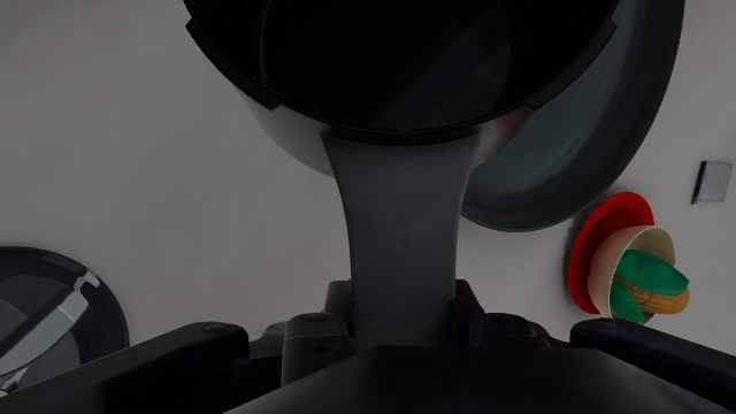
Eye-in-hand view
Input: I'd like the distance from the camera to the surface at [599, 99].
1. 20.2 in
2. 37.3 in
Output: 1
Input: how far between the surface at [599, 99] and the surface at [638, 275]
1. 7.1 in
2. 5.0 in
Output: 2
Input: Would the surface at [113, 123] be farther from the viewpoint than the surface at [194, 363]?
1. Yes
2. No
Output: 1
